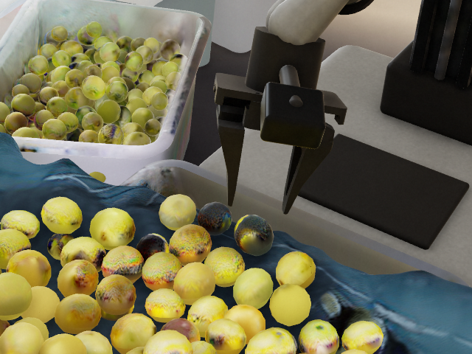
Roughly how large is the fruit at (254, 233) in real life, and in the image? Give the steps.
Actual size ≈ 3.5 cm
Edges: (254, 214), (254, 255)
Apparent size = 255 - 214 = 41 px
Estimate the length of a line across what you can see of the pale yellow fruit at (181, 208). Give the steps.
Actual size ≈ 3.2 cm
Edges: (160, 219), (194, 203)
Apparent size = √((194 - 160)² + (219 - 203)²) = 38 px
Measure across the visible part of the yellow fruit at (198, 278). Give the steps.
Actual size ≈ 3.2 cm
Edges: (179, 296), (210, 269)
Apparent size = √((210 - 179)² + (296 - 269)²) = 41 px
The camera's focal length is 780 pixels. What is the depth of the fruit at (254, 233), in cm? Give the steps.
Distance from the camera = focal length × actual size / apparent size = 780 × 3.5 / 41 = 66.6 cm
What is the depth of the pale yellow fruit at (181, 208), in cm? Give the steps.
Distance from the camera = focal length × actual size / apparent size = 780 × 3.2 / 38 = 65.7 cm
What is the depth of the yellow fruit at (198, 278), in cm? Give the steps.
Distance from the camera = focal length × actual size / apparent size = 780 × 3.2 / 41 = 60.9 cm
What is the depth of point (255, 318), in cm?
58.8
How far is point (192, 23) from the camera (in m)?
1.295
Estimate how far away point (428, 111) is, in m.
1.111
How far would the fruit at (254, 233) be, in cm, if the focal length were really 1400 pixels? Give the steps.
Distance from the camera = focal length × actual size / apparent size = 1400 × 3.5 / 41 = 119.5 cm
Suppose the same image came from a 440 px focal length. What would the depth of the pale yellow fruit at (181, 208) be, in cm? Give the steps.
Distance from the camera = focal length × actual size / apparent size = 440 × 3.2 / 38 = 37.1 cm
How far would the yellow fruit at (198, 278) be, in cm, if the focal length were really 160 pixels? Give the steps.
Distance from the camera = focal length × actual size / apparent size = 160 × 3.2 / 41 = 12.5 cm
